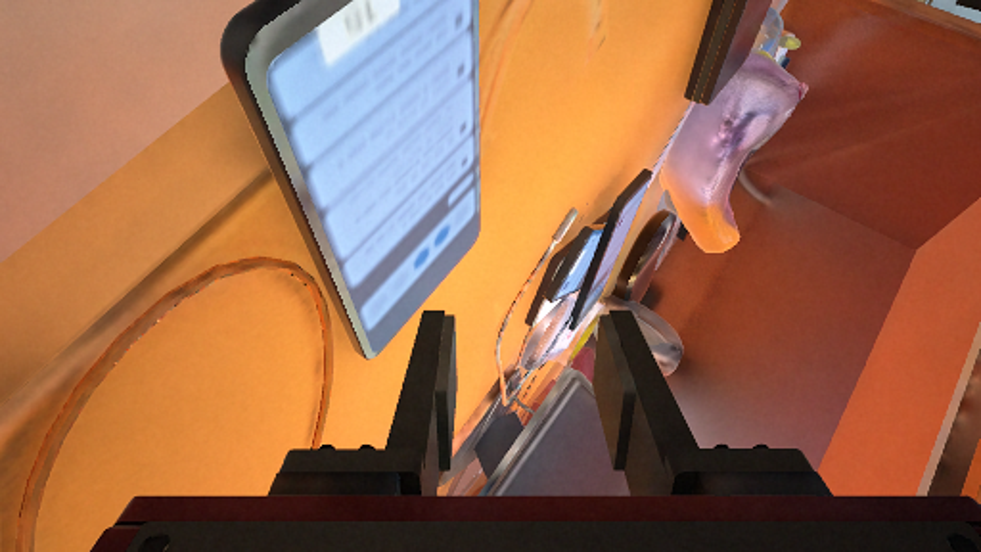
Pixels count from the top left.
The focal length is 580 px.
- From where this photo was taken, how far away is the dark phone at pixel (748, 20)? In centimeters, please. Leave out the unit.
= 47.8
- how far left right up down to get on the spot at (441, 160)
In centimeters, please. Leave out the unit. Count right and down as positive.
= [-2.9, -4.3]
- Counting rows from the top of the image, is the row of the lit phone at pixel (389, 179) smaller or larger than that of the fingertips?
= Smaller
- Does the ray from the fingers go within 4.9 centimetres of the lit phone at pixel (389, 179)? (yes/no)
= No
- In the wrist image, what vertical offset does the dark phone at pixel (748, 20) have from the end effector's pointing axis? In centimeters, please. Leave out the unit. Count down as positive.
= -6.8
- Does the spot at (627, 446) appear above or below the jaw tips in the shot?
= Below
